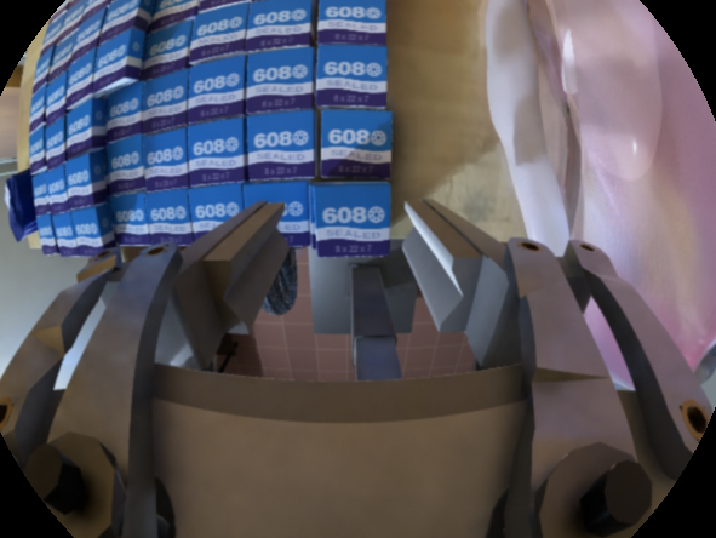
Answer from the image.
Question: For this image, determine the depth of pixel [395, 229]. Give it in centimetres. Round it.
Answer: 16 centimetres.

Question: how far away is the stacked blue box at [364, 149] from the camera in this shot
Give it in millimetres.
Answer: 125 millimetres.

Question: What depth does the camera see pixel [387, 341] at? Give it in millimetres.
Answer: 806 millimetres.

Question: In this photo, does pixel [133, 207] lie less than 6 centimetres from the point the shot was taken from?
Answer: No.

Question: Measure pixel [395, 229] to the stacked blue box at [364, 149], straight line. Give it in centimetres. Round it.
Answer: 5 centimetres.

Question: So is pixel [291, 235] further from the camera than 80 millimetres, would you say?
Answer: Yes.

